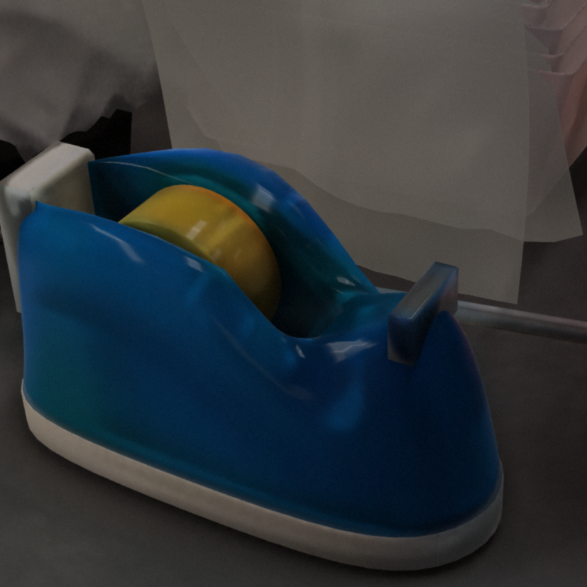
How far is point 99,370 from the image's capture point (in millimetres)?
300

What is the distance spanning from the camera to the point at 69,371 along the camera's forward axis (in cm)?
30.8

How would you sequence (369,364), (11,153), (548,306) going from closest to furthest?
(369,364), (548,306), (11,153)

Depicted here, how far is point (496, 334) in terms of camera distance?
35.8 centimetres

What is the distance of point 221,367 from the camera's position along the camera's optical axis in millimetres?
280

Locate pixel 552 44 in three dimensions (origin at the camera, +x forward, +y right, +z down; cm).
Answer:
(35.1, 6.6, -6.3)

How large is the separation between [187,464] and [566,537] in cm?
8.3

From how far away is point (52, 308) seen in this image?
0.302 meters

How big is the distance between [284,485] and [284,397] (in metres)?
0.021

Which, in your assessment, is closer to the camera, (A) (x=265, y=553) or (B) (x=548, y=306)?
(A) (x=265, y=553)

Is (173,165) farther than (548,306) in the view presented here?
No

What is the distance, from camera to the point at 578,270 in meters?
0.381

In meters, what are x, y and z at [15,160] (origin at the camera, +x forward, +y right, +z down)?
(0.409, -0.082, -0.039)

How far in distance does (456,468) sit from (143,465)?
0.071 meters

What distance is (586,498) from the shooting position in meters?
0.307

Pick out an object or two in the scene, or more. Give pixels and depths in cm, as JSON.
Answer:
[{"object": "blue tape dispenser", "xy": [367, 438], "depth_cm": 27.5}]

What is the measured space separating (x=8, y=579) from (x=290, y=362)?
0.078 m

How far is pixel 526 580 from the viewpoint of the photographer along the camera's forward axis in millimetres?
287
